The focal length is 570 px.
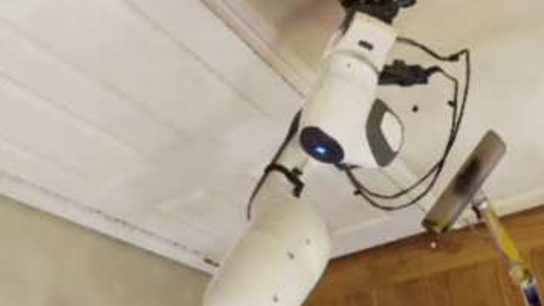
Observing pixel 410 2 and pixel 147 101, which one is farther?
pixel 147 101

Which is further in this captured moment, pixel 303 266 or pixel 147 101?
pixel 147 101

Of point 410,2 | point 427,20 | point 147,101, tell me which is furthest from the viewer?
point 147,101

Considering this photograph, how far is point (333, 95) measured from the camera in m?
0.753

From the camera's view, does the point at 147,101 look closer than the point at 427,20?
No

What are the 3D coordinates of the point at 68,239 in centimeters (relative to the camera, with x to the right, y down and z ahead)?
(-61.6, 26.1, 174.6)

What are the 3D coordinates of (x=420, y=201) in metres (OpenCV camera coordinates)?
(0.491, 0.158, 1.846)

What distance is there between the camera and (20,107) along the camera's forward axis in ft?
4.231

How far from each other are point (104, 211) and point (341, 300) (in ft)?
3.229

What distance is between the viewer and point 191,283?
7.119 ft

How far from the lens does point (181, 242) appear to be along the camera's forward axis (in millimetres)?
2027

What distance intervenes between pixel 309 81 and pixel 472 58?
1.208 feet

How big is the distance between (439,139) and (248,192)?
0.584m

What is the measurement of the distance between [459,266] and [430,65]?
3.354ft

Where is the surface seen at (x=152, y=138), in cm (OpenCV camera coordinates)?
(-29.9, -3.7, 143.3)

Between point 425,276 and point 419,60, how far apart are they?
1.086 metres

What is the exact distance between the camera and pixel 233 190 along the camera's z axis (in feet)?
5.607

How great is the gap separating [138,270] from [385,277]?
0.912 m

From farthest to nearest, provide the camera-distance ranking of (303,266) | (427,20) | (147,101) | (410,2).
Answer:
1. (147,101)
2. (427,20)
3. (410,2)
4. (303,266)

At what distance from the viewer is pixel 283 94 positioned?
131.0 centimetres

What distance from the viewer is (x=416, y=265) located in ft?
6.886

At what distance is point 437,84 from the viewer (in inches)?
51.71

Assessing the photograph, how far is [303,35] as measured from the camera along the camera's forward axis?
114.0 cm
